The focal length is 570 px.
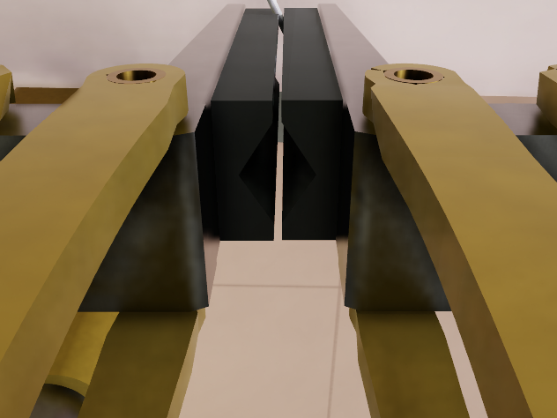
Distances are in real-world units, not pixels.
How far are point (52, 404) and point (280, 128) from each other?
777 millimetres

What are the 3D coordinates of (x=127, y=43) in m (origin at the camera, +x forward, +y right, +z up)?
(0.159, -0.042, 0.046)

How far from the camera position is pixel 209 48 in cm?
9.0

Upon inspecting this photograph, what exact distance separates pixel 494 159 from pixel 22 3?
0.495 ft

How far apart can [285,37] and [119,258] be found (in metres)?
0.055

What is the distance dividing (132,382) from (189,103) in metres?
0.031

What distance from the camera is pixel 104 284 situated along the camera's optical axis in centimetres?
6.5

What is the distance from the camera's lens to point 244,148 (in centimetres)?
7.2

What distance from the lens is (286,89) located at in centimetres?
7.3

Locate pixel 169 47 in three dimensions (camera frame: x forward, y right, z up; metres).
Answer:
(0.160, -0.030, 0.045)

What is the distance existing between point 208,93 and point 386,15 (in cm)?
9.9

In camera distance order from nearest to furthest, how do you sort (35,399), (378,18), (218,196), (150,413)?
(35,399) → (150,413) → (218,196) → (378,18)

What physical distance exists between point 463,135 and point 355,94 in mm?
27

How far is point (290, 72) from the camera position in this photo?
0.080 metres

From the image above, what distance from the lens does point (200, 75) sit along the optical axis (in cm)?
7.6

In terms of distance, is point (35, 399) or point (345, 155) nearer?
point (35, 399)

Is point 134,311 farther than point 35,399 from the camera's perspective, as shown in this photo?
Yes

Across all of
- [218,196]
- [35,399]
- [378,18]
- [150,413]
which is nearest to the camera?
[35,399]

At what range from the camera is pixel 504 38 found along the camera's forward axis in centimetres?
15.5

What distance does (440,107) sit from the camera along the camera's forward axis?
4.9 centimetres

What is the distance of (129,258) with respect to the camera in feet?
0.208

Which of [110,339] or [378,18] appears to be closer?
[110,339]

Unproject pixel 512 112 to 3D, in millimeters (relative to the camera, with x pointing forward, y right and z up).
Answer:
(62, 26, 11)
